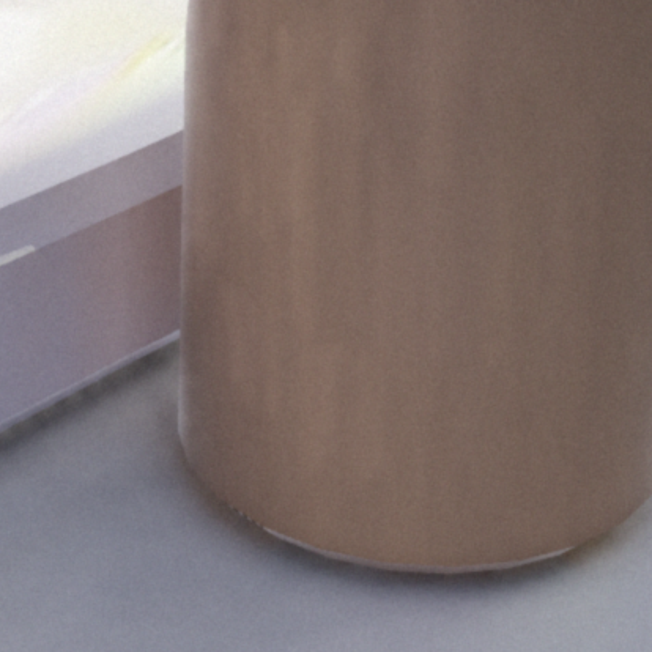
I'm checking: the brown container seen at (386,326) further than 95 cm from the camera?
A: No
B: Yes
A: No
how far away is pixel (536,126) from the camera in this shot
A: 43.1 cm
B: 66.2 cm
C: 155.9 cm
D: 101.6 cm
A: 43.1 cm
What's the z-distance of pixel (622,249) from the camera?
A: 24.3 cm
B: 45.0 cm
B: 45.0 cm
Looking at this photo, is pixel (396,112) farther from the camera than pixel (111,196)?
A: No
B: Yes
A: No
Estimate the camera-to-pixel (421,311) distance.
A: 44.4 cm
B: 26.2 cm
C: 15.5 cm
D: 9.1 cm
A: 44.4 cm
